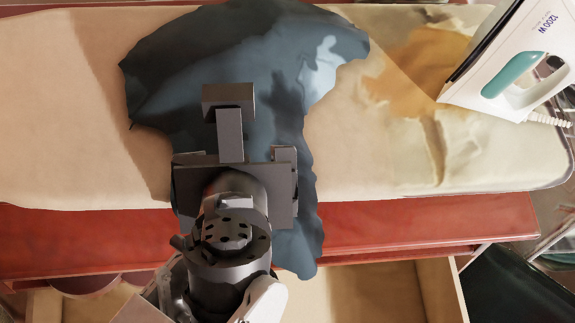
farther from camera: the white iron at (524, 37) or the point at (227, 220)? white iron at (524, 37)
Looking at this photo, is the point at (273, 241) or the point at (478, 103) farther from where the picture was taken? point at (478, 103)
Work out how far the white iron at (524, 37) is from the point at (273, 241). Answer in cm. Just the number. 36.8
Which one's nearer, the point at (357, 240) or the point at (281, 184)? point at (281, 184)
Could you check which is nearer to the camera, the point at (339, 301) or the point at (28, 260)? point at (28, 260)
If I drew a straight line from the point at (28, 260) to the point at (227, 220), how long would it be, in cm? Just the number. 41.8
